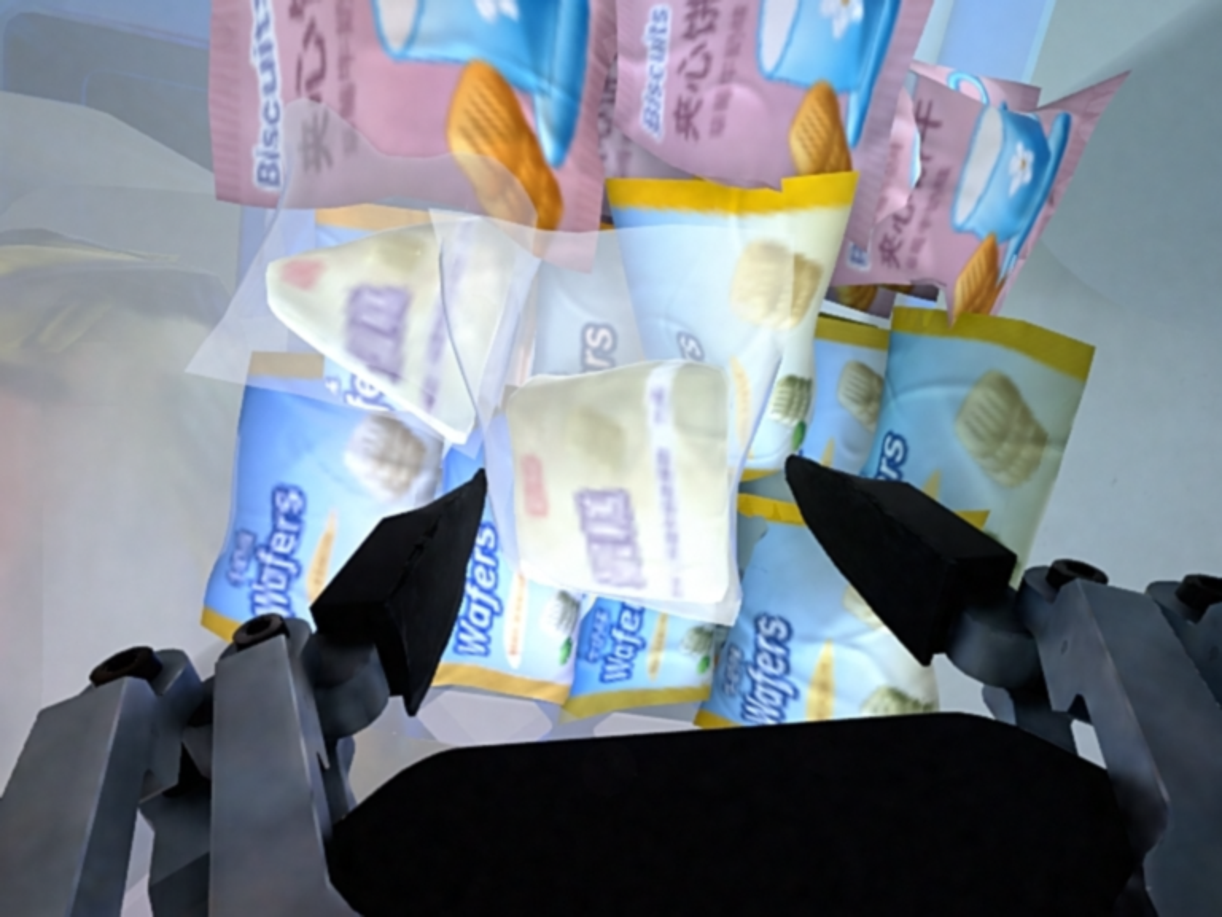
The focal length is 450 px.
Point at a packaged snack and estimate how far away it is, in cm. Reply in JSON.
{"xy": [661, 357], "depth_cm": 9.7}
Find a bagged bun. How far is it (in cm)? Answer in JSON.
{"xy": [355, 330], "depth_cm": 11.9}
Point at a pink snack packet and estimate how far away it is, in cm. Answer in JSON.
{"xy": [977, 230], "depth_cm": 14.0}
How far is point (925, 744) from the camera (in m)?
0.04
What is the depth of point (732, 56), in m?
0.11
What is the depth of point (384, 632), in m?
0.07
